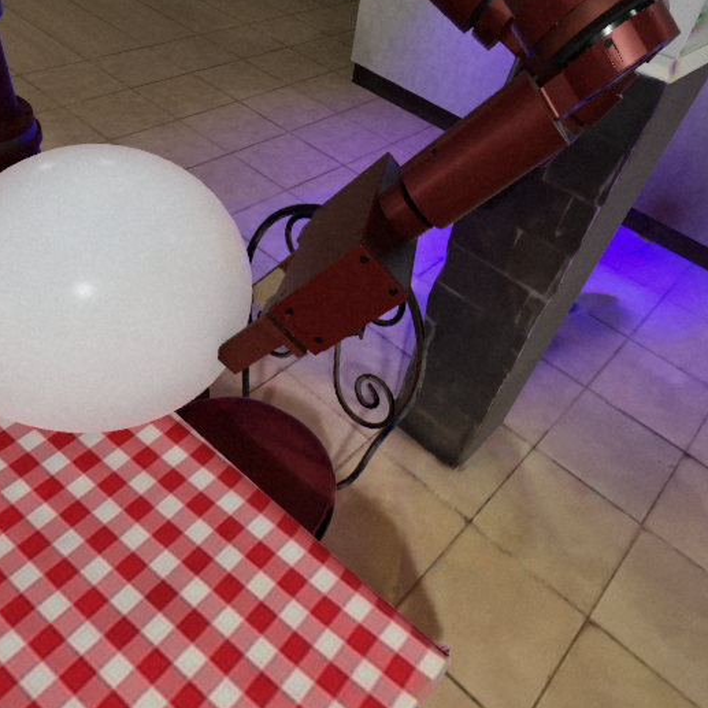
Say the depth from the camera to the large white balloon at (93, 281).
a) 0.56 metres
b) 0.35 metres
b
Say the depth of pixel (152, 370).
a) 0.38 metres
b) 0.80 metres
a
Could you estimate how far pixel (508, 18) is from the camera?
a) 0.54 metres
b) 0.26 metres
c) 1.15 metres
a
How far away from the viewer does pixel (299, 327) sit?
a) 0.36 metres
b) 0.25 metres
a
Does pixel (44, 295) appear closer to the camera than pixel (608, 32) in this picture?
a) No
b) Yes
a
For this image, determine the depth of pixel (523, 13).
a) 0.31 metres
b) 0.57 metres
a
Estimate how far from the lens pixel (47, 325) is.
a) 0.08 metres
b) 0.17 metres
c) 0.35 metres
c
